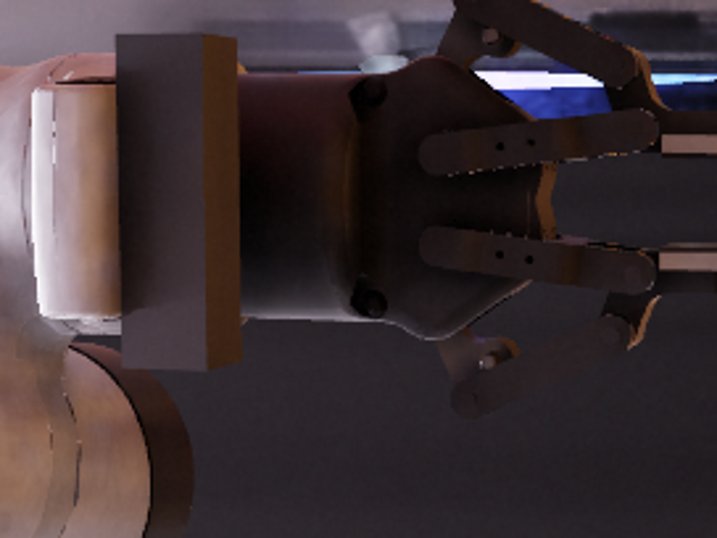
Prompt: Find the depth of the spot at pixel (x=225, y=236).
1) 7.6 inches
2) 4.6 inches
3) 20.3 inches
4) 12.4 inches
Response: 3

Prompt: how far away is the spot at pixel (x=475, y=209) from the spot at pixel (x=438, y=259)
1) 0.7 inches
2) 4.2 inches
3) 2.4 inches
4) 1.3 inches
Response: 1

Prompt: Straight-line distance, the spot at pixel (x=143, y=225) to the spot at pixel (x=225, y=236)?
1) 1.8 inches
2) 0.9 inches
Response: 2

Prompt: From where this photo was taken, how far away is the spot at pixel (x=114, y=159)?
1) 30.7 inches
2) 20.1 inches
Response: 2

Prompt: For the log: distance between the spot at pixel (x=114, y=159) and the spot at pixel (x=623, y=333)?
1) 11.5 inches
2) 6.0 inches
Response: 2

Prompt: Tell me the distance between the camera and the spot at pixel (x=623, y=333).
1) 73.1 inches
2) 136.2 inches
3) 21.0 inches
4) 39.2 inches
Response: 3

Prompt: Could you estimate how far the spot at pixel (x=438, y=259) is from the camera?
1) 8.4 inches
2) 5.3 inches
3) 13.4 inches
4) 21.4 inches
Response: 4

